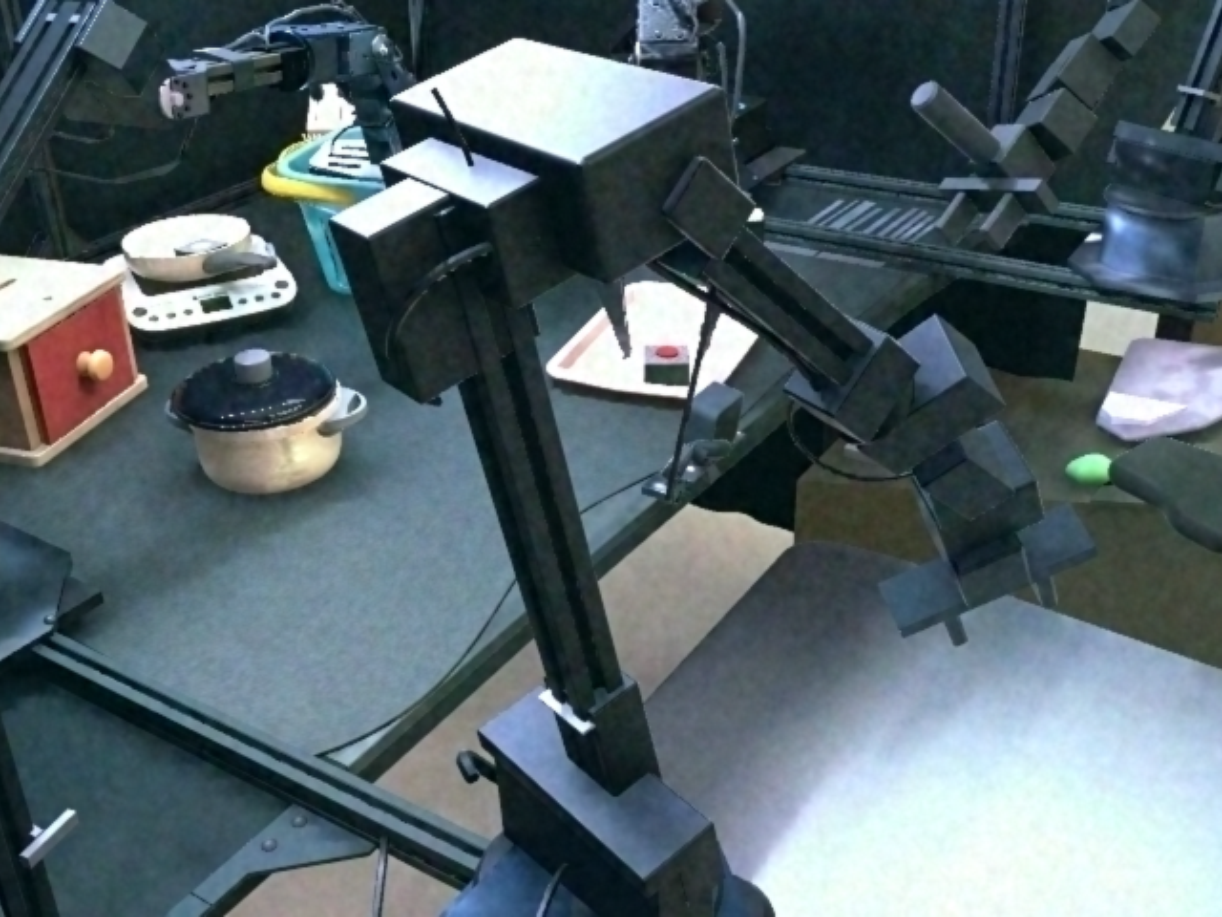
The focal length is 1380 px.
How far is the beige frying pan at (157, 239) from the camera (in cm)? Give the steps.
Real size ≈ 11.6 cm
Opposite edges: (124, 256), (251, 239)
Apparent size = √((251 − 124)² + (256 − 239)²) = 128 px
Distance from the camera = focal length × real size / apparent size = 1380 × 11.6 / 128 = 125.1 cm
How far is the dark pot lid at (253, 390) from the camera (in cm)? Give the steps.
Real size ≈ 11.8 cm
Opposite edges: (173, 390), (336, 390)
Apparent size = 336 − 173 = 163 px
Distance from the camera = focal length × real size / apparent size = 1380 × 11.8 / 163 = 99.9 cm
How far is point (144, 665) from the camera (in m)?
0.822
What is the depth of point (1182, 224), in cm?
117.4
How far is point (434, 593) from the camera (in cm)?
87.5
